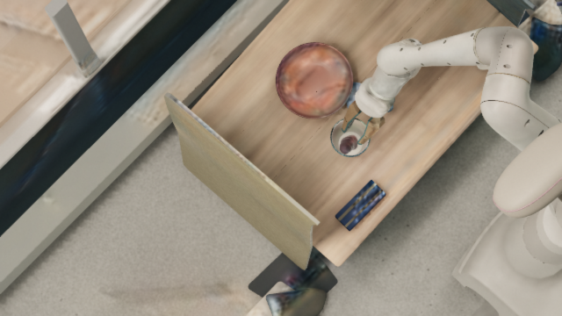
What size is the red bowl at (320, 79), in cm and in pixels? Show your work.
True span ≈ 20.6 cm
Edge pixels: (287, 107), (341, 53)
Span in pixels = √((341 - 287)² + (107 - 53)²) = 76 px
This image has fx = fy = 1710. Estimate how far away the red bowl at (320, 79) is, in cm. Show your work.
Depth = focal length · true span / span in pixels = 1710 · 20.6 / 76 = 463.5 cm
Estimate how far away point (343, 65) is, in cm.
458.5
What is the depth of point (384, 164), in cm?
457.7
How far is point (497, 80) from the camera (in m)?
3.91
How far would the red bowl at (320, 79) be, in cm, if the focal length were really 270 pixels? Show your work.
Depth = focal length · true span / span in pixels = 270 · 20.6 / 76 = 73.2 cm
